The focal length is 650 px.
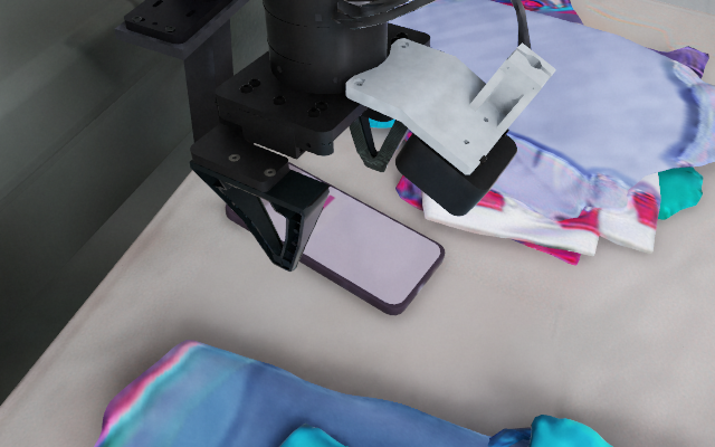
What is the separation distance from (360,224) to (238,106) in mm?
227

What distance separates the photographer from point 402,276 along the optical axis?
0.476 m

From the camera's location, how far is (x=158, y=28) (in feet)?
2.139

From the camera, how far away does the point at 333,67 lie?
0.947 feet

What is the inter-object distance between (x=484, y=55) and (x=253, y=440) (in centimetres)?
44.4

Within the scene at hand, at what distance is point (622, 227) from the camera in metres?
0.525

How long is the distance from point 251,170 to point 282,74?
0.159 feet

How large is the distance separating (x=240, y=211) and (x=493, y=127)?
13.5 cm

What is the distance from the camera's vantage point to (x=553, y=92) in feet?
1.991

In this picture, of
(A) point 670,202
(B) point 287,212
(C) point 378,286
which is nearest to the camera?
(B) point 287,212

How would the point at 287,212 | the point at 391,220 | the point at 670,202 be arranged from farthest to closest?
the point at 670,202 → the point at 391,220 → the point at 287,212

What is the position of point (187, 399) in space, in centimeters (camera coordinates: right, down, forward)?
(-9.6, 9.9, 36.4)

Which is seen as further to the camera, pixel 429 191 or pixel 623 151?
pixel 623 151

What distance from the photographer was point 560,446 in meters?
0.356

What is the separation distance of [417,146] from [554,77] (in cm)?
39.6

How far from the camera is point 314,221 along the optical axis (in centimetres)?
31.3

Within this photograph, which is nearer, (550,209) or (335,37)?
(335,37)

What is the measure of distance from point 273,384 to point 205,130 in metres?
0.533

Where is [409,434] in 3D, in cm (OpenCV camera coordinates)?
(2.9, 11.9, 36.5)

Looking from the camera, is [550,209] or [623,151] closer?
[550,209]

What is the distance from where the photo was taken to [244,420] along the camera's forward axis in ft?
1.175

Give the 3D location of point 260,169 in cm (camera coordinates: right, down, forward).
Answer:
(-4.4, -2.4, 29.1)

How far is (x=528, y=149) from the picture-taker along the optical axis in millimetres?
542
